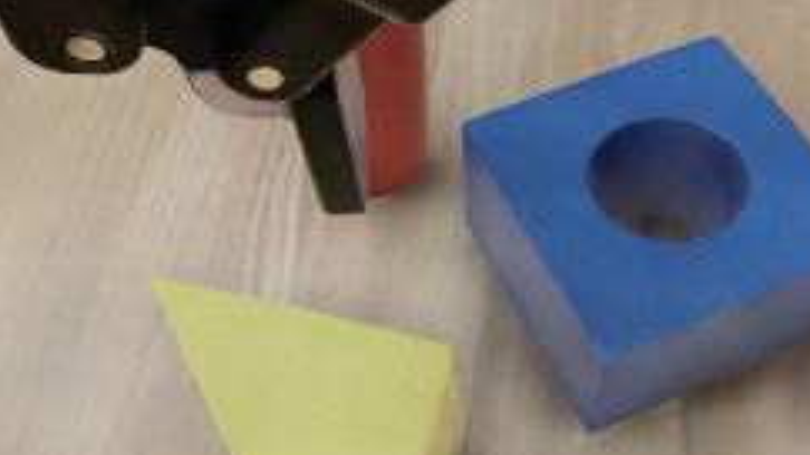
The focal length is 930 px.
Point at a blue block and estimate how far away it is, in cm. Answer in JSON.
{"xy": [637, 329], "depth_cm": 20.1}
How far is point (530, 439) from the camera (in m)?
0.23
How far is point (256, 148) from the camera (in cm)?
27.9
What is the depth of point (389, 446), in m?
0.19
